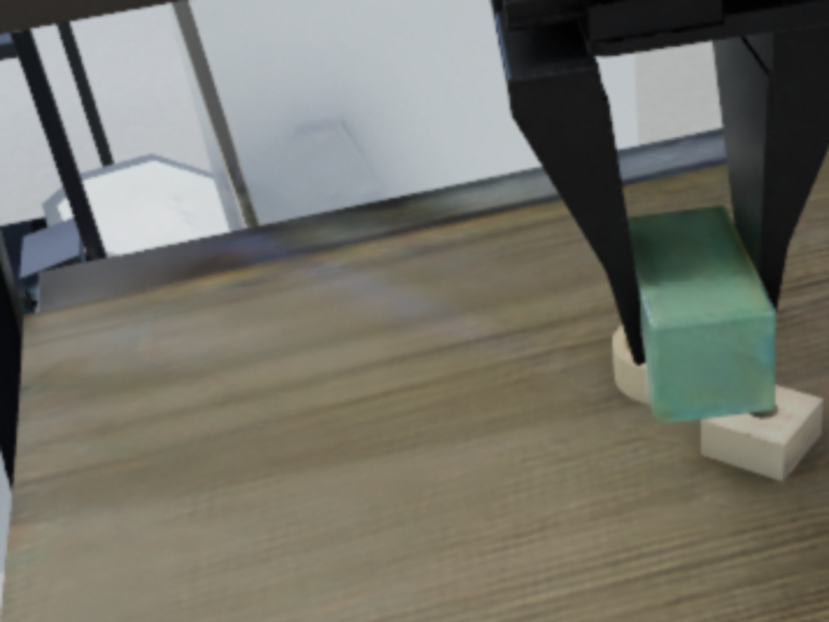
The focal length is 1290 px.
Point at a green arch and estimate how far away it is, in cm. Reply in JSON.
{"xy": [692, 252], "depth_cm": 32.8}
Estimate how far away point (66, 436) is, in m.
0.466
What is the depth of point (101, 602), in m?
0.394
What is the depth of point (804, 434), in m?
0.410
